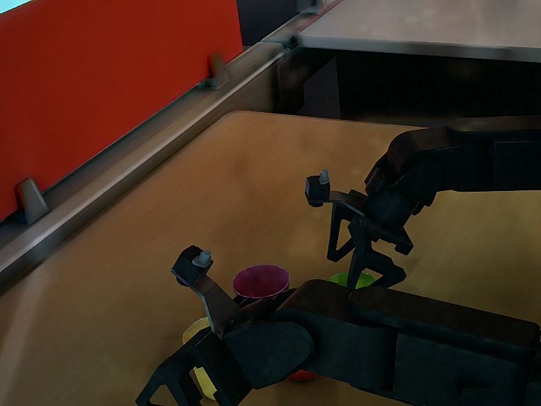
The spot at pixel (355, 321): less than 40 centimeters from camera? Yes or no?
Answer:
No
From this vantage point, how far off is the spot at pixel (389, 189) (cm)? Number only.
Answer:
95.4
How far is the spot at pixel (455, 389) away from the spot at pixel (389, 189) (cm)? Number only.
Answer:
35.9
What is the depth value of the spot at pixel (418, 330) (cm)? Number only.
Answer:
63.7
